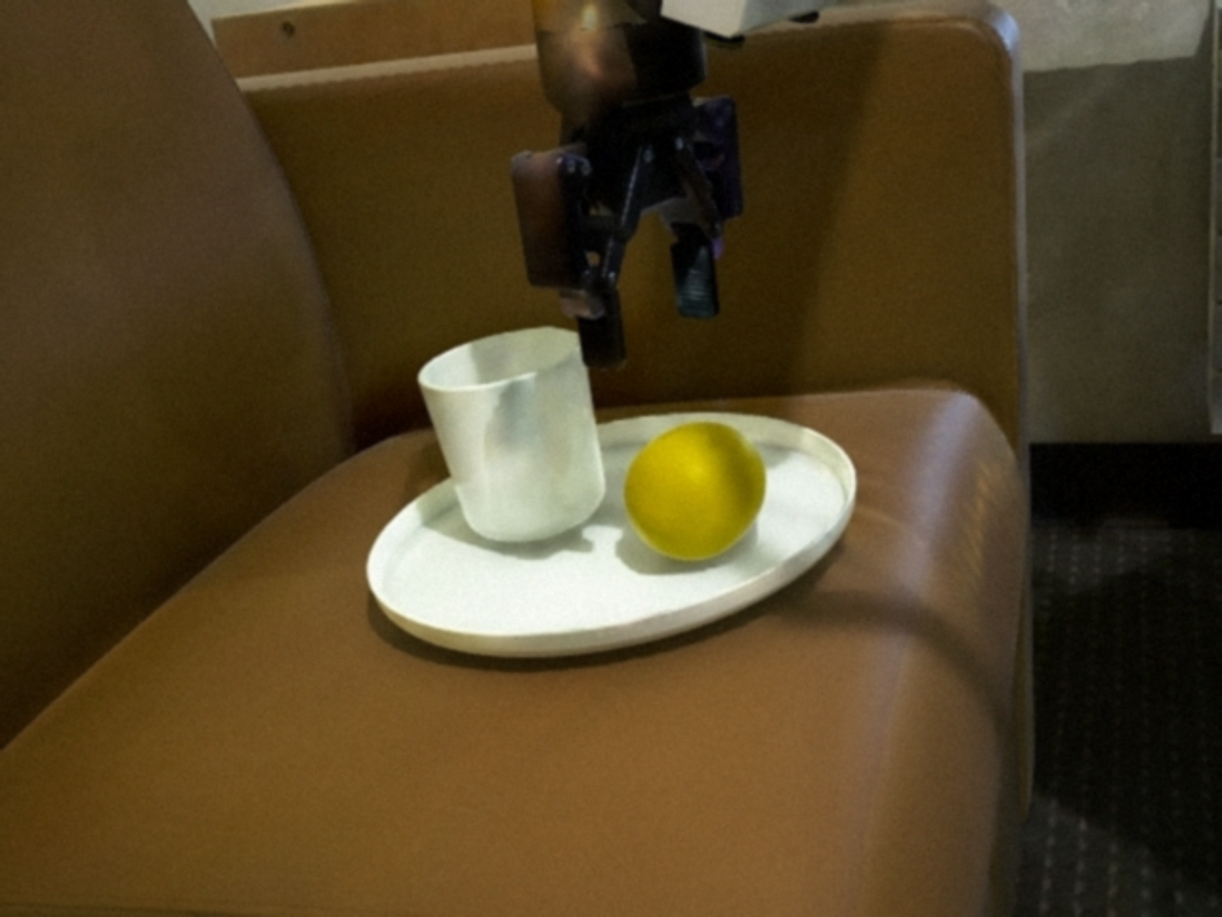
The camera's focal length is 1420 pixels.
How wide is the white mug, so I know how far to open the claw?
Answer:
3.3 inches
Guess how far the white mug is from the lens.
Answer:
29.3 inches
